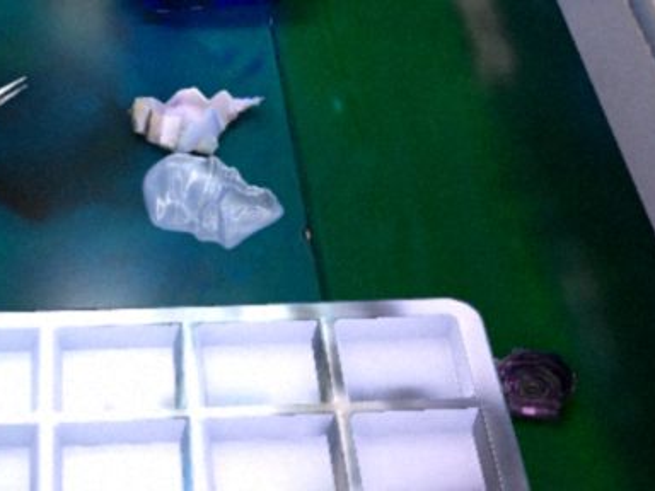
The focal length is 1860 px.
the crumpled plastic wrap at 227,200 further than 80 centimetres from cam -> Yes
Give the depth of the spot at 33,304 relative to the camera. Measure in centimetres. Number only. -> 107.9
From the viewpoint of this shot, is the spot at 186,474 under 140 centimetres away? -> Yes
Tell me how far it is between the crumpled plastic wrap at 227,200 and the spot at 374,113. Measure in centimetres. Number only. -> 16.1
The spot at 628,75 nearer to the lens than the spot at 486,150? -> Yes
